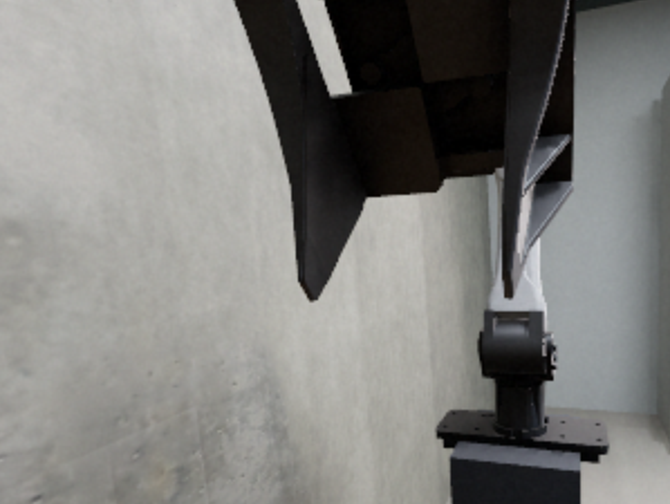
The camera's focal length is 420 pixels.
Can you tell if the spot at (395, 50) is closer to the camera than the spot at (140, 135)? Yes
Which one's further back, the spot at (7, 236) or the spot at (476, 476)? spot at (7, 236)
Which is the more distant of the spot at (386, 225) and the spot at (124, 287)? spot at (386, 225)
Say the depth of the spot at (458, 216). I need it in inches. 78.6
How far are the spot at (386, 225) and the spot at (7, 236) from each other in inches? 36.1
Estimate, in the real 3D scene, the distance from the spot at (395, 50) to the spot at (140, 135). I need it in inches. 22.9
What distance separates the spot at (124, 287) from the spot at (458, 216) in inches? 64.2
